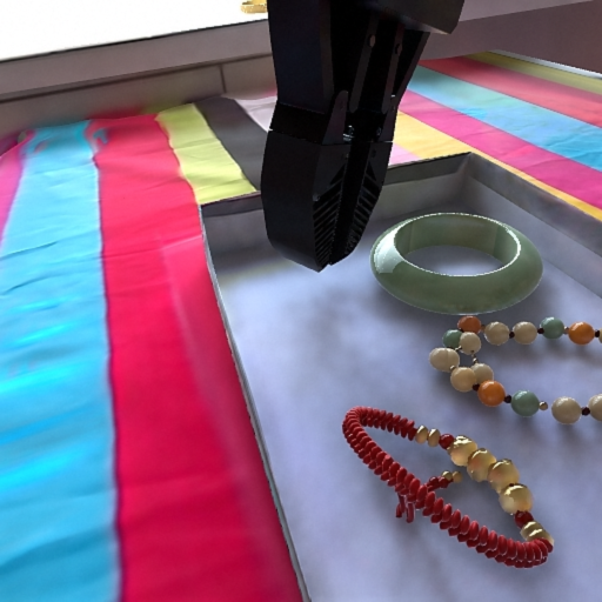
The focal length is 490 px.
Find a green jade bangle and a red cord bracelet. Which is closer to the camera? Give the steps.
Green jade bangle: at (437, 287), depth: about 22.2 cm
Red cord bracelet: at (482, 470), depth: about 15.8 cm
Comparison: 15.8 < 22.2
Closer: red cord bracelet
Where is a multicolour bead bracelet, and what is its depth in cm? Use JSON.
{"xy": [466, 332], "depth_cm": 20.7}
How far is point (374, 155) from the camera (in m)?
0.227
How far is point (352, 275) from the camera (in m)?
0.266
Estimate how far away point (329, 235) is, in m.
0.224
